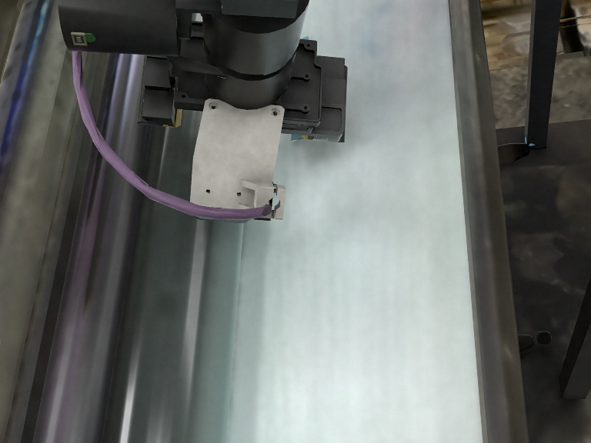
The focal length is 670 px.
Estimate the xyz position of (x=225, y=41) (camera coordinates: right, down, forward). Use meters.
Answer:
(-0.037, -0.095, 0.355)

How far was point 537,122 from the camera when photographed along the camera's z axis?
143.2cm

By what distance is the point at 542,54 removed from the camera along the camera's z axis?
1233 mm

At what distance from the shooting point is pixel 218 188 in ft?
1.410

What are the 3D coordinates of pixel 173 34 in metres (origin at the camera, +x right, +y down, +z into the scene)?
(-0.063, -0.097, 0.344)

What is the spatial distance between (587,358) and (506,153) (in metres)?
0.619

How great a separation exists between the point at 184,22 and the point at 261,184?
0.372ft

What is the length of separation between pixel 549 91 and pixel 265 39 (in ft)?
3.709

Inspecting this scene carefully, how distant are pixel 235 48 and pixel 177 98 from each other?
9.0cm

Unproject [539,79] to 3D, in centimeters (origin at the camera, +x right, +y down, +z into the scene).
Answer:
(47.4, -27.6, 129.9)

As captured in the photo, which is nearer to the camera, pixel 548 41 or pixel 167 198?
pixel 167 198

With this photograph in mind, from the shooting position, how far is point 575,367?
1053 mm

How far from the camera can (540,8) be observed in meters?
1.125

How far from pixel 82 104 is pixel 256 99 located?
10.6 centimetres

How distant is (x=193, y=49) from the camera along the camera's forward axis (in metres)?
0.446

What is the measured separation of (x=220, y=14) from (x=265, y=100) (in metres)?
0.095

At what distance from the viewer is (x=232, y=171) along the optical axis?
0.428m

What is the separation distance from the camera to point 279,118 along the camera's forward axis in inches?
17.06

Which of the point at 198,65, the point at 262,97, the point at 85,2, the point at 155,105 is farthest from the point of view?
the point at 155,105

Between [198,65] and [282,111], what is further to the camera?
[282,111]

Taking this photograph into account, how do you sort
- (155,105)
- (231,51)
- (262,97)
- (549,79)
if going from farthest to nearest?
(549,79)
(155,105)
(262,97)
(231,51)

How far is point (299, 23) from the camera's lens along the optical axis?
0.352 metres

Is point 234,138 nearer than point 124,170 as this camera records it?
No
